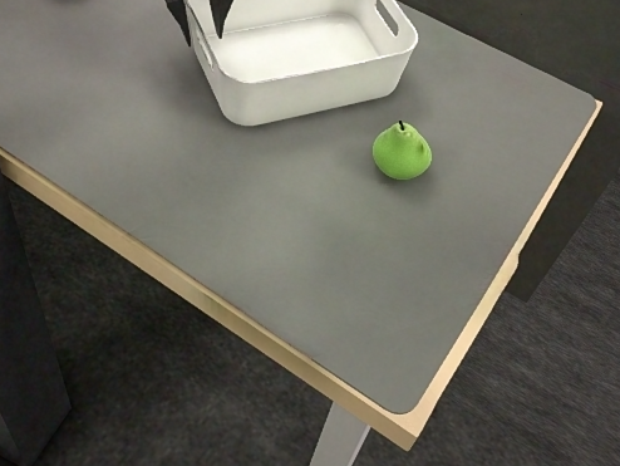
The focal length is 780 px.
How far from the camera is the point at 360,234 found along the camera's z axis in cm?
95.0

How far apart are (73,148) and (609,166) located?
0.99 meters

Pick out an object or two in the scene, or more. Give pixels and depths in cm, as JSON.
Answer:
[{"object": "green pear", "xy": [395, 150], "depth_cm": 95.3}, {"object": "white container", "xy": [319, 5], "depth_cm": 115.3}]

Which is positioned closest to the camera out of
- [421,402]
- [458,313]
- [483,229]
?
[421,402]

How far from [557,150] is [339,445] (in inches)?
19.61

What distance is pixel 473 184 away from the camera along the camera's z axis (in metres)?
1.02

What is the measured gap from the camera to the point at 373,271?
92.2cm

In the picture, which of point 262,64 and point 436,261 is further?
point 262,64

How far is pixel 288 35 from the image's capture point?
3.728 ft

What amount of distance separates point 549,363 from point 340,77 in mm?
1053

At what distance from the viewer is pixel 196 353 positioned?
1.69 m

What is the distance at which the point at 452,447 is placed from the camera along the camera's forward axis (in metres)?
1.64

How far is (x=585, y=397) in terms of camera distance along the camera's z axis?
1745 mm

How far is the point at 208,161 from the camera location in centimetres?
98.5

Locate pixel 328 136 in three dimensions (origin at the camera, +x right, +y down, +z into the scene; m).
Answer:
(0.024, -0.130, 1.035)

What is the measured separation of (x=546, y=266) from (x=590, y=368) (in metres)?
0.26

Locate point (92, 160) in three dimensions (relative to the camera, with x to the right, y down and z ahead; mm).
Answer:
(-272, -91, 963)

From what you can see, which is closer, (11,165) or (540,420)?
(11,165)
